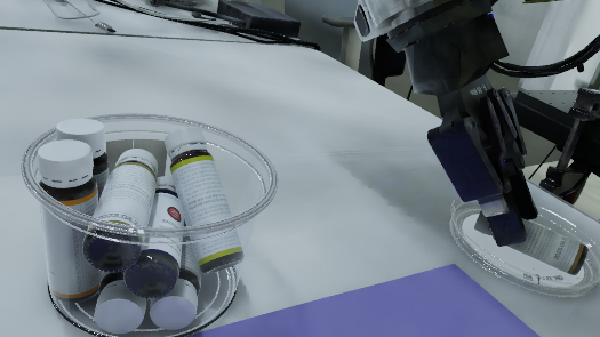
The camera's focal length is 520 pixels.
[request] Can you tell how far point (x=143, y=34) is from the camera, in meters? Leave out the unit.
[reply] 0.711
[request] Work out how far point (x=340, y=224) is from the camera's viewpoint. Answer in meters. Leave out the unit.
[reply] 0.378
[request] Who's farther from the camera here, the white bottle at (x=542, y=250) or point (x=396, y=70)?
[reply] point (x=396, y=70)
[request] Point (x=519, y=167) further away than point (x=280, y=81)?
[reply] Nope.
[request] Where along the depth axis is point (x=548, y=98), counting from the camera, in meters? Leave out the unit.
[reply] 0.615
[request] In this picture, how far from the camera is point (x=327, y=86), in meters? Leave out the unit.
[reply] 0.678
